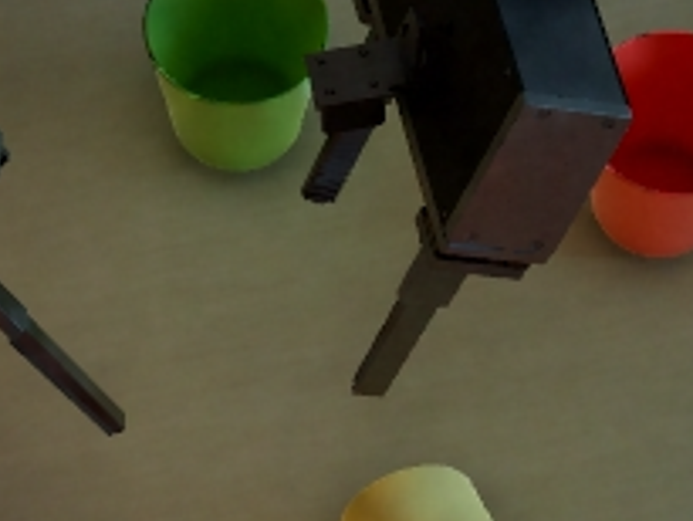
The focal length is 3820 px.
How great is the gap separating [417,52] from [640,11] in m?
0.328

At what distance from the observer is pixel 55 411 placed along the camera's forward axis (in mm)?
1588

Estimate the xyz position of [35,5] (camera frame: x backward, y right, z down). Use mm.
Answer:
(-1671, -136, -111)

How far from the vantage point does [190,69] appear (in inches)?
64.82

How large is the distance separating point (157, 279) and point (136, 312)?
18 mm

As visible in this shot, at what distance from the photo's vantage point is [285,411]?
159.1 cm

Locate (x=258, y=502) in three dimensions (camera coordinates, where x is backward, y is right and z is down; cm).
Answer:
(-157.3, -3.6, 10.0)

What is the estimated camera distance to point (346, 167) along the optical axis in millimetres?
1498

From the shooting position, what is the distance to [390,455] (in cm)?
158.3

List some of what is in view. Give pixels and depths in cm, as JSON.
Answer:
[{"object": "green plastic cup", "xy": [211, 1], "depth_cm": 161.8}]

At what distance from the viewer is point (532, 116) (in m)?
1.306

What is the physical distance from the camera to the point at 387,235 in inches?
64.04

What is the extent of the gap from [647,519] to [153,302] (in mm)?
227

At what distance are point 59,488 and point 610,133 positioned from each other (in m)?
0.356

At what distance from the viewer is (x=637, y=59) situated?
5.206 feet
